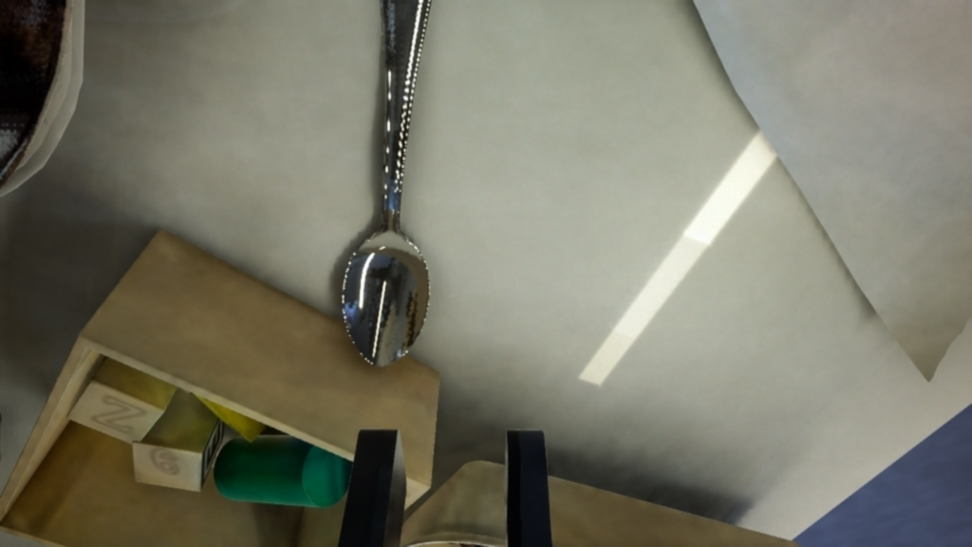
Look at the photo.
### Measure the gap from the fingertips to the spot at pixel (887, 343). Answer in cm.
approx. 24.3 cm

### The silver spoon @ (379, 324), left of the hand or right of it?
left

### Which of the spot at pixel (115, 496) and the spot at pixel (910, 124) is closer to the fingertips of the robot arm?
the spot at pixel (910, 124)

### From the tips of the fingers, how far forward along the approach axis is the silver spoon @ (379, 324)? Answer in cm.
approx. 11.2 cm

